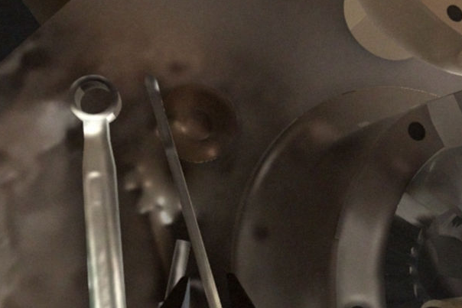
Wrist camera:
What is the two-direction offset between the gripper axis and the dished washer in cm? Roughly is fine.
right 1 centimetre, then up 4 centimetres
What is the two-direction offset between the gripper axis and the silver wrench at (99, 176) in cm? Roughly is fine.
left 6 centimetres, then up 3 centimetres
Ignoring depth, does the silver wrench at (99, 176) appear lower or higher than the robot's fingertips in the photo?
higher
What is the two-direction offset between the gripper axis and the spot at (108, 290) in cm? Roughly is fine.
left 5 centimetres, then down 2 centimetres
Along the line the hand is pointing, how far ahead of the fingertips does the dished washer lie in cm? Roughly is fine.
8 centimetres
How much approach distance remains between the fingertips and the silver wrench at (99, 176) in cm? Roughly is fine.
5 centimetres
